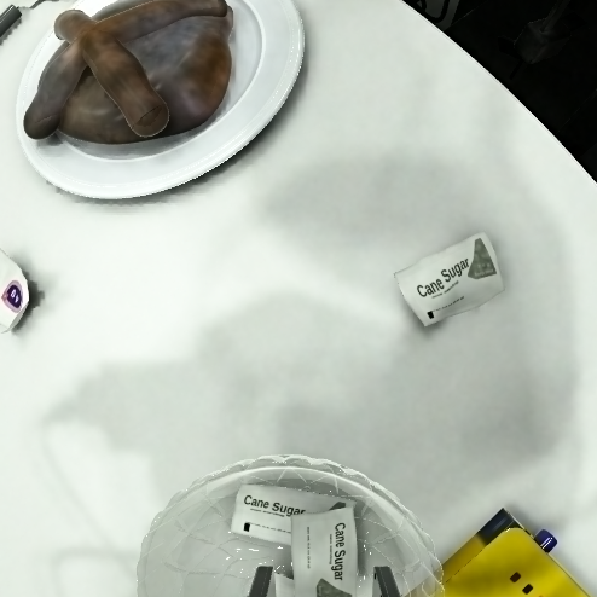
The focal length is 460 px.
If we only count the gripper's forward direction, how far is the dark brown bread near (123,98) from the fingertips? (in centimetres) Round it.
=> around 2 cm
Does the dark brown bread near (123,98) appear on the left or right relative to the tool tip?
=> left
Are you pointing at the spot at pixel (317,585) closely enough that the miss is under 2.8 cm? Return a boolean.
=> true
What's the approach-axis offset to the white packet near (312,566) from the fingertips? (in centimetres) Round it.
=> around 4 cm
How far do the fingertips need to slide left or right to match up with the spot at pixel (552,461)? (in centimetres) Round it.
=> 12 cm to the right
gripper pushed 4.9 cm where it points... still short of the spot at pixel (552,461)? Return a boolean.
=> true
